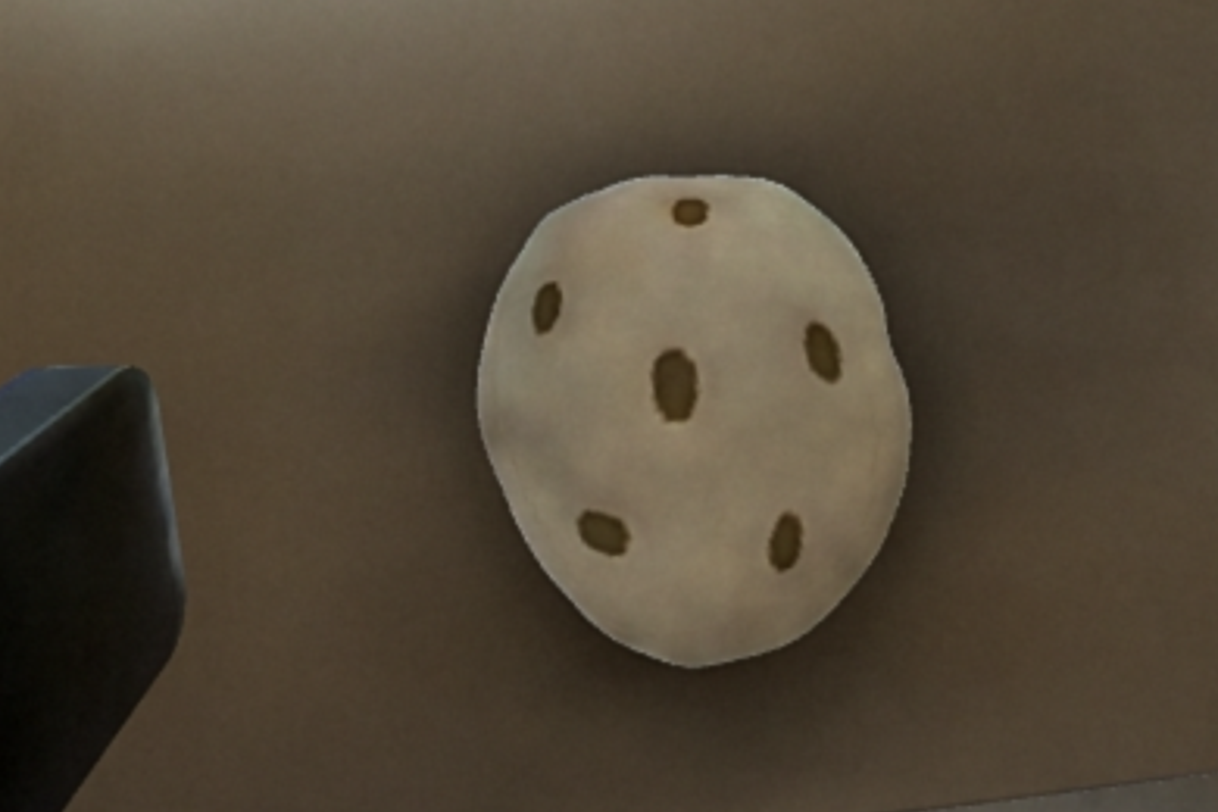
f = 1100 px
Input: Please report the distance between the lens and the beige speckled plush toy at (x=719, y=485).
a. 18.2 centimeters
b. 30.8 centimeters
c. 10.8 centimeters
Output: c.
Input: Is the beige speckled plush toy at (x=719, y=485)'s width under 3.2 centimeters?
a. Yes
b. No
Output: b.
